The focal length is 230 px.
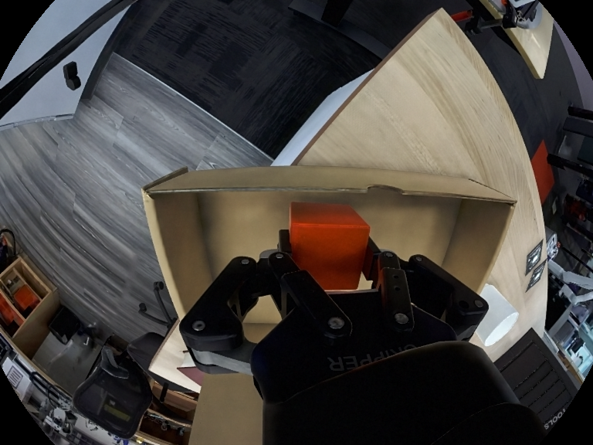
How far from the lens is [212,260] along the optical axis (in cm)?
24.2

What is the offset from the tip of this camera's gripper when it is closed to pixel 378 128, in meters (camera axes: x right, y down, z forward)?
(0.059, -0.103, 0.021)

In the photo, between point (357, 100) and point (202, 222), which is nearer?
point (357, 100)

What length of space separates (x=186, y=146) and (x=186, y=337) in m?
1.136

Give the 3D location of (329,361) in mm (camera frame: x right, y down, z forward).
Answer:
(11, 45, 63)

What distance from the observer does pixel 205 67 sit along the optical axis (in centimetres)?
83.6

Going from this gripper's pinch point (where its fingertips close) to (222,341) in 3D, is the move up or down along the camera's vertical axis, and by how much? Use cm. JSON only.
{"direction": "down", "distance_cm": 2.8}

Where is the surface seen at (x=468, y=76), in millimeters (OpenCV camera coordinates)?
(193, -164, 165)

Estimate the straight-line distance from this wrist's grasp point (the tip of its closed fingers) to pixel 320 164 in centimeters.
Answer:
7.6

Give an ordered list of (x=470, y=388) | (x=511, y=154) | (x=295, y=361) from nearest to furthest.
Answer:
(x=470, y=388), (x=295, y=361), (x=511, y=154)

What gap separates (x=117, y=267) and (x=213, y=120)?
1.277 m

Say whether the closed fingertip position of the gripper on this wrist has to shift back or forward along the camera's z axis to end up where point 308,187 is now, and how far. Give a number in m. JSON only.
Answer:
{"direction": "back", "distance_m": 0.042}

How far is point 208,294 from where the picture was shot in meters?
0.087

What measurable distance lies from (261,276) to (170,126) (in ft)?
3.763

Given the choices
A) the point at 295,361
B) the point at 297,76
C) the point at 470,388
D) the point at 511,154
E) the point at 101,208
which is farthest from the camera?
the point at 101,208

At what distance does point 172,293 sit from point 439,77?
32.9 cm

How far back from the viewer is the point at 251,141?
39.71 inches

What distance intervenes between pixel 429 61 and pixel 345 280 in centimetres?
22.9

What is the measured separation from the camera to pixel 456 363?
0.032 metres

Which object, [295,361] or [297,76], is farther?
[297,76]

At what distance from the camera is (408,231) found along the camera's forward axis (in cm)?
23.8

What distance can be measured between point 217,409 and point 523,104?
7.050 ft

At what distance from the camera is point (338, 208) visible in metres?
0.175

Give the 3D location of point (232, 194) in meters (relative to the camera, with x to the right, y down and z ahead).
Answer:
(-0.062, -0.027, 0.211)

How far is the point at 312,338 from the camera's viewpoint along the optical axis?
0.237ft

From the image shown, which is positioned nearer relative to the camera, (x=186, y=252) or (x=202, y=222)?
(x=186, y=252)

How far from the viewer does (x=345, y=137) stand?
0.646ft
